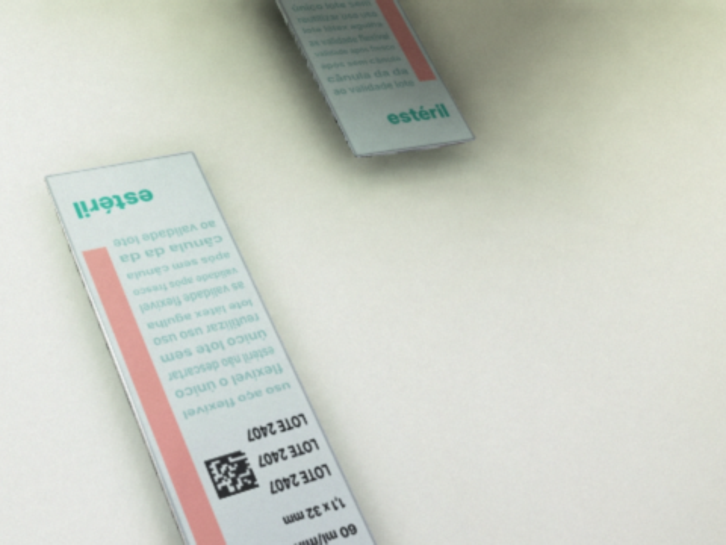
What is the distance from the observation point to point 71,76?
0.295 m

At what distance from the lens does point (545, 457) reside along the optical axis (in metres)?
0.269

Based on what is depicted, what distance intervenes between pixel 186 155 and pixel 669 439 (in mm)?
136

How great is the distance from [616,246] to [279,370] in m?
0.111

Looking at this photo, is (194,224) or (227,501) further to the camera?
(194,224)

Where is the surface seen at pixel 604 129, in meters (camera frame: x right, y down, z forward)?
(0.071, -0.042, 0.341)

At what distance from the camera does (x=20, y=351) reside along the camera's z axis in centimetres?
24.7

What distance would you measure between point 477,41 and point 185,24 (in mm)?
88

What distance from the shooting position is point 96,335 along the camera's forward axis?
10.02 inches

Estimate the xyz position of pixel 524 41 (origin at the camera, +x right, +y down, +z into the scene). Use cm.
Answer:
(4.9, -7.1, 35.4)

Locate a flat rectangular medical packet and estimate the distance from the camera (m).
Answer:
[185,268], 0.261 m

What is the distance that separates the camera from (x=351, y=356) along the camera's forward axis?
270 millimetres

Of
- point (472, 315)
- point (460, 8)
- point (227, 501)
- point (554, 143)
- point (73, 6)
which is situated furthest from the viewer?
point (460, 8)

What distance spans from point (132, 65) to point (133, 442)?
10.9 centimetres

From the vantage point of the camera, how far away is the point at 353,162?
30.5cm

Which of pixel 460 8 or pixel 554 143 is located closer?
pixel 554 143

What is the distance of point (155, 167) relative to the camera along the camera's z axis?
275mm

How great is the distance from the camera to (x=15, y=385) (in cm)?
24.2
